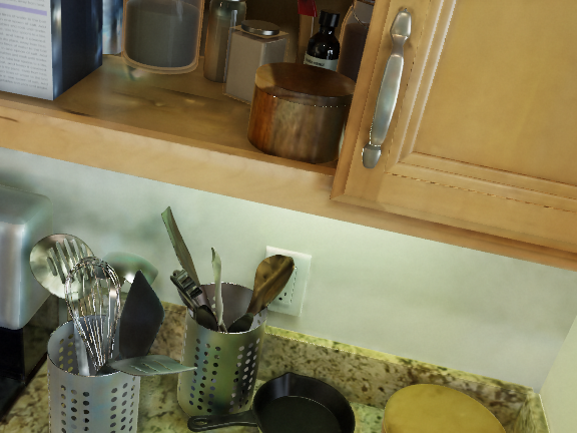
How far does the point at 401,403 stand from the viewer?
0.955 meters

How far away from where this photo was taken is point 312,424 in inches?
38.99

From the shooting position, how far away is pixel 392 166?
20.76 inches

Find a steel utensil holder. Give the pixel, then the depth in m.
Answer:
(215, 398), 0.930 m

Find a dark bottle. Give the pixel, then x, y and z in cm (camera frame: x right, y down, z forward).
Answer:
(326, 41), at (3.9, -18.1, 66.5)

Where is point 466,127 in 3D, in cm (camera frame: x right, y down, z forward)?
(14.0, -7.0, 51.2)

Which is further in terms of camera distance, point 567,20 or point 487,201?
point 487,201

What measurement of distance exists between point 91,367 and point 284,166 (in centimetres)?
50.7

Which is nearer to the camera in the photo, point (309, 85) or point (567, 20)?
point (567, 20)

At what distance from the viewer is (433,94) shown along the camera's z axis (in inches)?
19.81

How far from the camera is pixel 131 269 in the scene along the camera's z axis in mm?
882

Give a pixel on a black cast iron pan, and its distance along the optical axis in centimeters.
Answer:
[299, 395], 103.7 centimeters

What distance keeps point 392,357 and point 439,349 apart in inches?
2.87

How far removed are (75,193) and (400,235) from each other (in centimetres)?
49.4

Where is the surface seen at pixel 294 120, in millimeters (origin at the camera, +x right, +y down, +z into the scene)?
(5, -84, 564)

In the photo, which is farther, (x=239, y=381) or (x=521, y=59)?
(x=239, y=381)

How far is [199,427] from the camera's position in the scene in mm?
911

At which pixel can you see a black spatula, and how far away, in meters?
(138,319), 0.764 meters

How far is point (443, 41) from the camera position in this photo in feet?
1.580

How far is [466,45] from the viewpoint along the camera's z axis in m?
0.483

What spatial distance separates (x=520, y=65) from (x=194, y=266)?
63.6 cm
